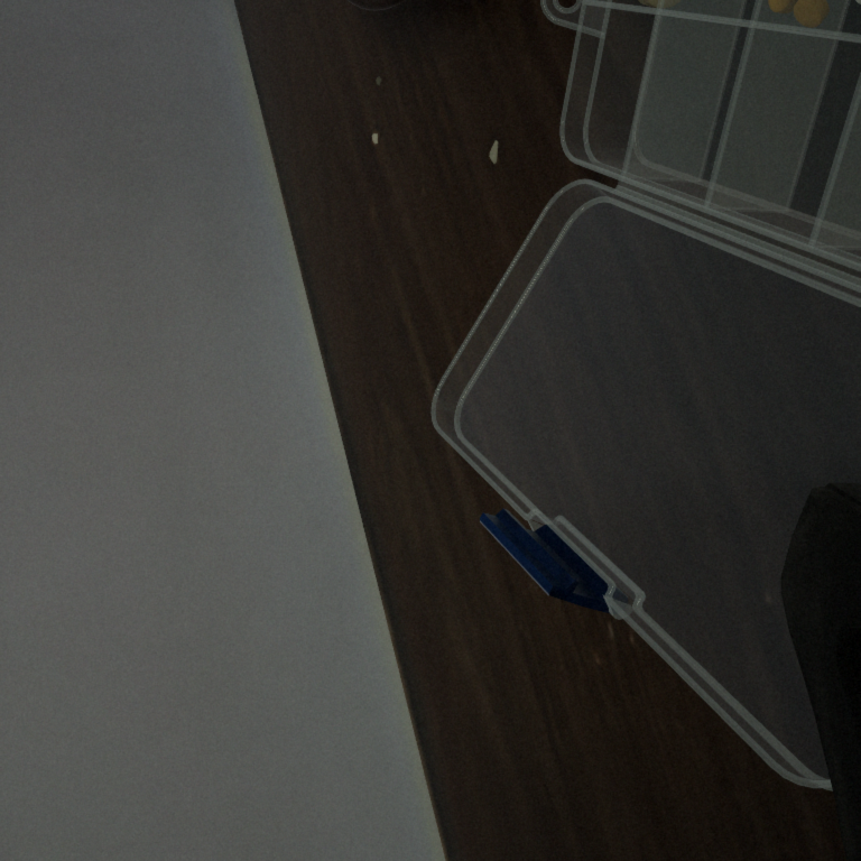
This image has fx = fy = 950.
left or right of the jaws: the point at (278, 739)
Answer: Left, I think.
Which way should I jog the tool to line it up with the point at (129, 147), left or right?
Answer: Going by the photo, left.
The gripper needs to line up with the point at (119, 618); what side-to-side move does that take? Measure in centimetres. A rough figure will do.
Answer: Roughly 12 centimetres to the left.
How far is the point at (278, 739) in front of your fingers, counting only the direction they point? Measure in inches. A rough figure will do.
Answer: That'd be 7 inches.
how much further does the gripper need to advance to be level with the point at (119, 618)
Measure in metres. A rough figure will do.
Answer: About 0.20 metres, forward only.
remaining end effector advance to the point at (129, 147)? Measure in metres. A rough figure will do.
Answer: 0.40 metres ahead.
